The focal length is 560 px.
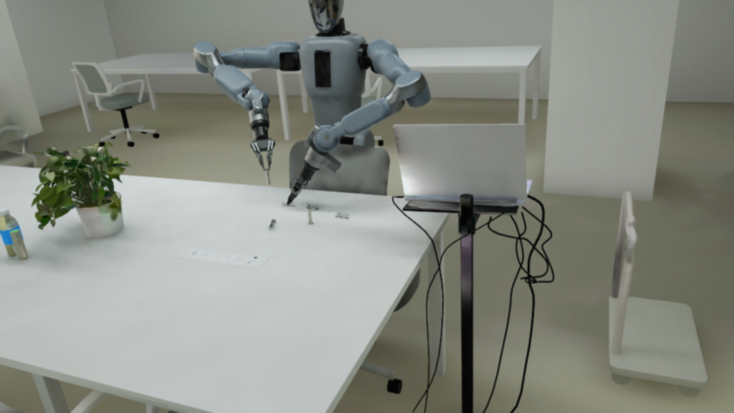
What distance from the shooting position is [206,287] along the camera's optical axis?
5.241ft

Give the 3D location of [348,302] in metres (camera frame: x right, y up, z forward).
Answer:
(-0.048, -0.251, 1.477)

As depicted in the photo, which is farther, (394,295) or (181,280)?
(181,280)

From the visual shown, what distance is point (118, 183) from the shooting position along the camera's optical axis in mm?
2521

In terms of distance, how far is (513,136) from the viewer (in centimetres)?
149.1

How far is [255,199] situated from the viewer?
2.215 metres

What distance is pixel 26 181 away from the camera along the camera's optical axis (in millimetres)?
2643

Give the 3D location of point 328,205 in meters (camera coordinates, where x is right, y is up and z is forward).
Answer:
(-0.144, 0.004, 2.108)

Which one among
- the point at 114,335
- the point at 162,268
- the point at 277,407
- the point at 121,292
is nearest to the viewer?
the point at 277,407

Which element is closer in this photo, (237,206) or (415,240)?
(415,240)

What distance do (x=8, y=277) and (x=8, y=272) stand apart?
40 millimetres

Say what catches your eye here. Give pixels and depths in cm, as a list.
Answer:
- laptop stand (466, 370): 175.9 cm
- green plant (102, 212): 192.9 cm

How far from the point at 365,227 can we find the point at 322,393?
31.85 inches

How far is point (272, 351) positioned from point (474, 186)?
73.3 cm

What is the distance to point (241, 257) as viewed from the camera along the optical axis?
175.0 centimetres

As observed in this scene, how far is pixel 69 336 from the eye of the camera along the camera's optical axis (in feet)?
4.648

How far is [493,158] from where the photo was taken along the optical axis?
1.548 metres

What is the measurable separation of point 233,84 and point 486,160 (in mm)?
1127
